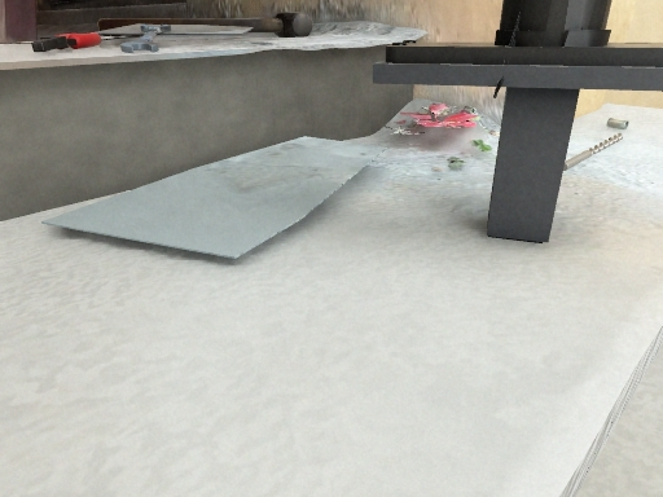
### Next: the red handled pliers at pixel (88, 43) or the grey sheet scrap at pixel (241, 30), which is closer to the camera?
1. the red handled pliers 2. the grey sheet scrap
1

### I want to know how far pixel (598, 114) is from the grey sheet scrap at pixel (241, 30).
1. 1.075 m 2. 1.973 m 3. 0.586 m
3

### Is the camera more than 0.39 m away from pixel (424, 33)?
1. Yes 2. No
1

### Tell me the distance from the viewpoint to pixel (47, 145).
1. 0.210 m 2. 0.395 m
2

